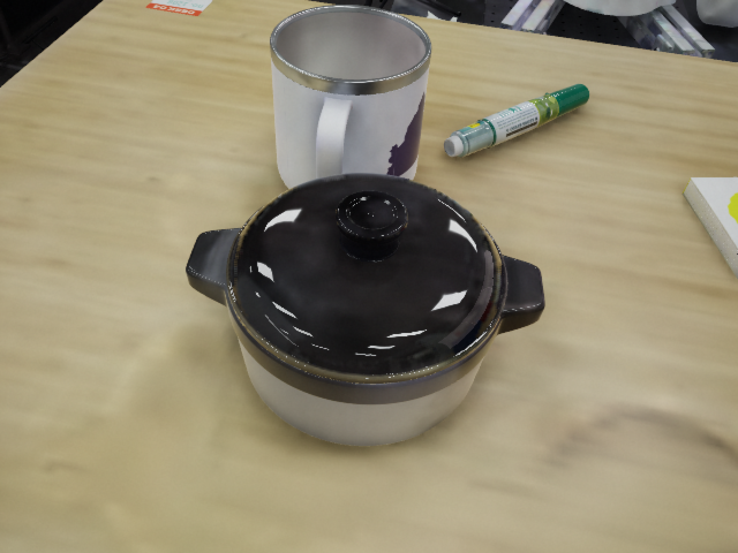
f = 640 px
the white drink container at (375, 119) depth = 344 mm
the spot at (235, 62) depth = 520 mm
the black pot lid at (321, 262) depth = 267 mm
the grey pot at (390, 413) depth = 266 mm
the spot at (337, 85) depth = 328 mm
the green marker at (514, 121) depth = 451 mm
